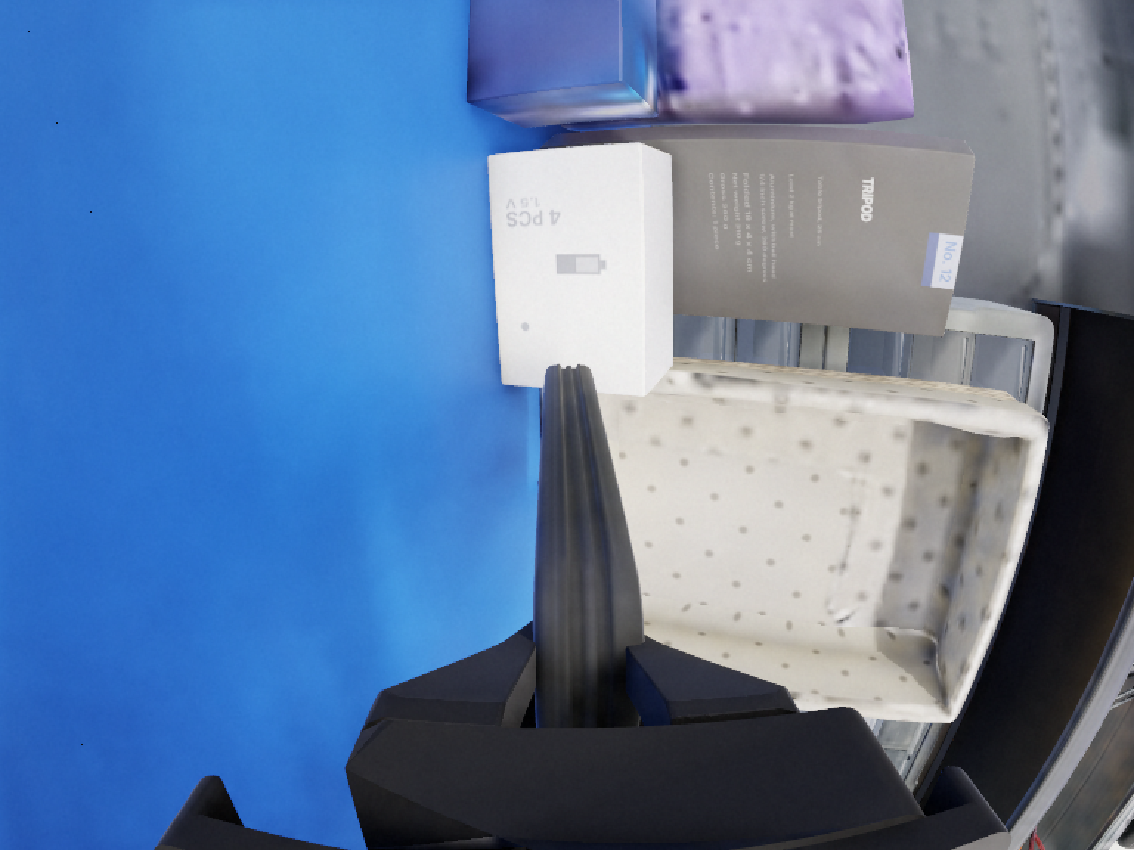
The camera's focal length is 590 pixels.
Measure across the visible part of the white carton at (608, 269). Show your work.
True span ≈ 10.7 cm
Opposite edges: (495, 273), (673, 268)
Span in pixels = √((673 - 495)² + (273 - 268)²) = 178 px
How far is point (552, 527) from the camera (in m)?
0.14
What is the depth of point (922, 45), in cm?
45.3
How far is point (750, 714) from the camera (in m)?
0.07
